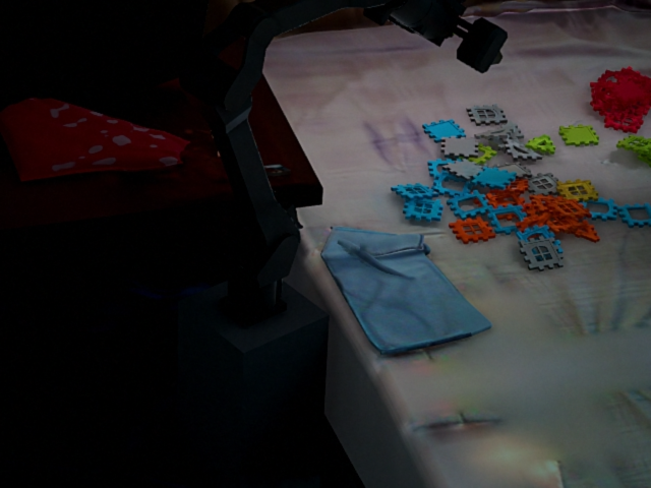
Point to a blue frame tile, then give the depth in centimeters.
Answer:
(493, 222), 299.3 centimeters

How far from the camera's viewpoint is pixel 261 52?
2570 millimetres

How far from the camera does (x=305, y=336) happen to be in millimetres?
2801

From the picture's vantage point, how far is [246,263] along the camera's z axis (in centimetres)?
274.8

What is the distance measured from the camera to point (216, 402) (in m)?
2.833

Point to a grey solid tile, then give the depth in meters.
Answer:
[460, 171], 3.086 meters

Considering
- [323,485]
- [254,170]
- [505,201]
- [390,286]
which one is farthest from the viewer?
[323,485]

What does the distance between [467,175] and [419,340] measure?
0.393 m

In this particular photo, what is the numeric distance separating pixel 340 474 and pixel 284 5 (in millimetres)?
677

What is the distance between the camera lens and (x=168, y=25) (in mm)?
3008

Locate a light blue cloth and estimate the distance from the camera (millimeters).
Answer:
[356, 259], 2902 millimeters

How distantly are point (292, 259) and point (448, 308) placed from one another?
0.220m

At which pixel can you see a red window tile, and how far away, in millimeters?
(634, 129), 3227 millimeters

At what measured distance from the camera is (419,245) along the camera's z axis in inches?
115.10

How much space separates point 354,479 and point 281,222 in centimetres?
36.5

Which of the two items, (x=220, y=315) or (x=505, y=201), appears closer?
(x=220, y=315)

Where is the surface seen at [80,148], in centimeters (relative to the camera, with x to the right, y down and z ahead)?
(-32.4, -12.6, 287.8)

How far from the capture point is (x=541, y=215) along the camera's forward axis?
9.885 ft

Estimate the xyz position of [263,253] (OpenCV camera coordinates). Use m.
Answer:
(-0.078, 0.012, 2.738)

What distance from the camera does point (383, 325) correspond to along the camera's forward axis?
2.782 metres

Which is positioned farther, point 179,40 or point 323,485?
point 323,485

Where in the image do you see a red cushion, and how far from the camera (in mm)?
[67,140], 2887 mm
